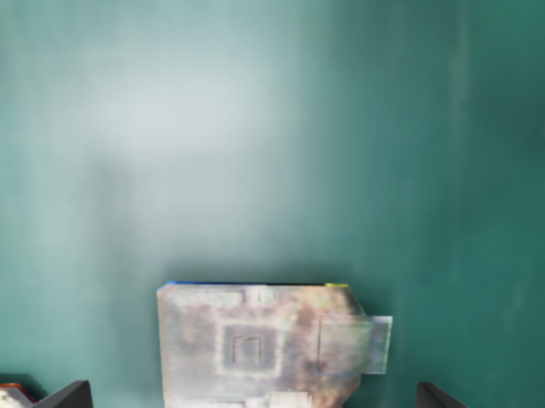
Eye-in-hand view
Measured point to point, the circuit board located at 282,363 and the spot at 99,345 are 52mm apart.
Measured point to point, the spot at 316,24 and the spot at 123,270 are 79mm apart.
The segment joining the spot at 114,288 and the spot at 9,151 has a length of 43mm.
